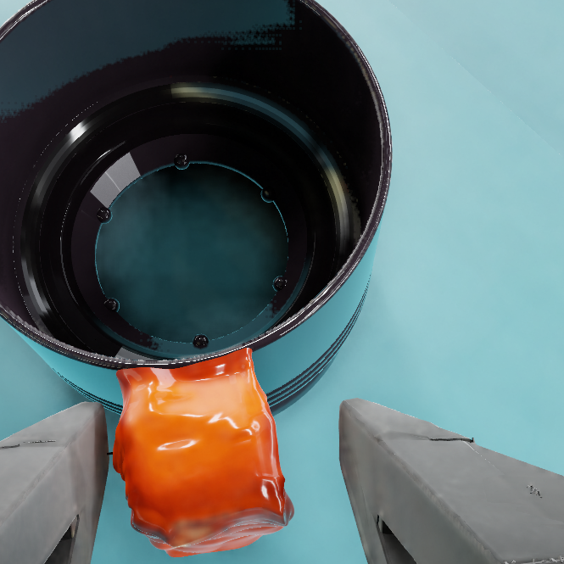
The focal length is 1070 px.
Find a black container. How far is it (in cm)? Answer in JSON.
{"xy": [28, 149], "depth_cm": 20.6}
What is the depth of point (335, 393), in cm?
22.4
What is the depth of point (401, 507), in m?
0.129
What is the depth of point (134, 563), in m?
0.216
